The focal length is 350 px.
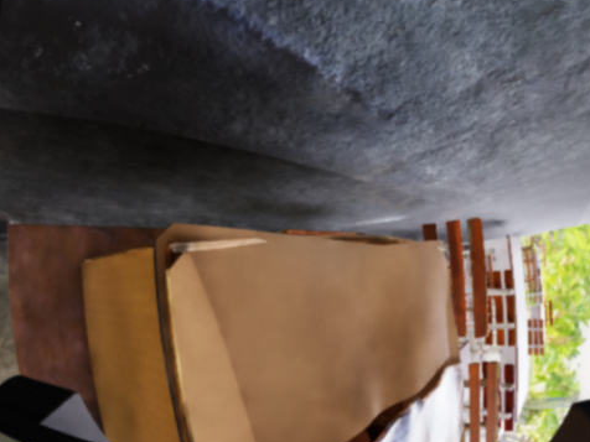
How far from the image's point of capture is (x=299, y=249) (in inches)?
9.15

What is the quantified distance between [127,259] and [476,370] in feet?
4.355

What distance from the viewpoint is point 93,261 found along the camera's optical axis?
258 millimetres

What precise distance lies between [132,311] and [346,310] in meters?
0.156

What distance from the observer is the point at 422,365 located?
1.064 feet

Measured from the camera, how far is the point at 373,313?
29.4 centimetres

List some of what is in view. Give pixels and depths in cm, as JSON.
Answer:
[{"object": "brown slat", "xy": [482, 331], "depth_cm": 97.3}]

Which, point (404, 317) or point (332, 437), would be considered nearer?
point (332, 437)

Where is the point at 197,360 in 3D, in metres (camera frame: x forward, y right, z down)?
(0.156, -0.047, 0.066)

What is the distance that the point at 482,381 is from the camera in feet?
3.695

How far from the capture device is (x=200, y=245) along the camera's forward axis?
0.174 meters

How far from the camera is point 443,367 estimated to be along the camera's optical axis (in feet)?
1.309

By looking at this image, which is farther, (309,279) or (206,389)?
(309,279)

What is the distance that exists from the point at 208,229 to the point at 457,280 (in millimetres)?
1042

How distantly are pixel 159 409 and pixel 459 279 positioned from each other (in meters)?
1.058

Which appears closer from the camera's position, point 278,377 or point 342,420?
point 278,377

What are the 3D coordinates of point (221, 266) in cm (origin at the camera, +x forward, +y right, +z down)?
(18.5, -3.9, 2.4)

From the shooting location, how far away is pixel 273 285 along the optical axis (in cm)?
21.1
